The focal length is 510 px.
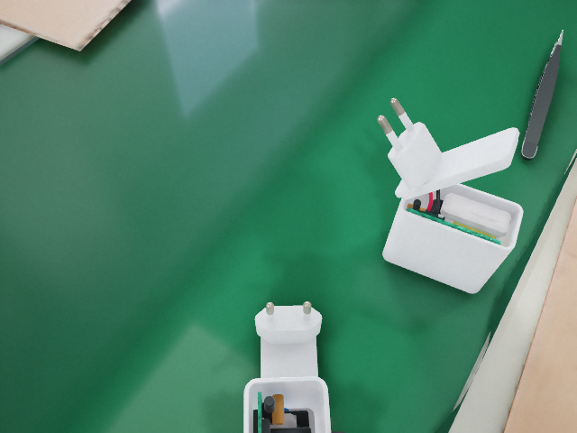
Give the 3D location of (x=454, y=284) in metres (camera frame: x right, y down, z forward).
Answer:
(0.096, 0.039, 0.293)

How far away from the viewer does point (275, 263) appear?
1.004 ft

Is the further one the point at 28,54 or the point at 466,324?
the point at 28,54

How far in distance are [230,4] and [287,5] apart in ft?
0.159

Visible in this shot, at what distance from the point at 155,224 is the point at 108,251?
3.2 centimetres

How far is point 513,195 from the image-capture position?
333 mm

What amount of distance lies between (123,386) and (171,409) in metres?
0.030

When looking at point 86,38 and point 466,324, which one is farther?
point 86,38

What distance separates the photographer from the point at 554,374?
10.36 inches

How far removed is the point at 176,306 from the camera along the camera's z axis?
0.957 ft

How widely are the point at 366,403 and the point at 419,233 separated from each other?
93 millimetres

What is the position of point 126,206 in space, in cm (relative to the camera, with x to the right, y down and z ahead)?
(-10.4, -0.7, 32.7)

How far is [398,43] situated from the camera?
0.409 metres

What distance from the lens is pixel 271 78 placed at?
38.9cm

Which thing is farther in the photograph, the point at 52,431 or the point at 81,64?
the point at 81,64

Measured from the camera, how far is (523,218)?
1.061 ft

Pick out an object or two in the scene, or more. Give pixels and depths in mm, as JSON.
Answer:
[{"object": "dark grey tweezers", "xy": [552, 66], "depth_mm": 381}, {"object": "white plug", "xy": [279, 338], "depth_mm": 267}]

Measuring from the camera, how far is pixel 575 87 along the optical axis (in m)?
0.384
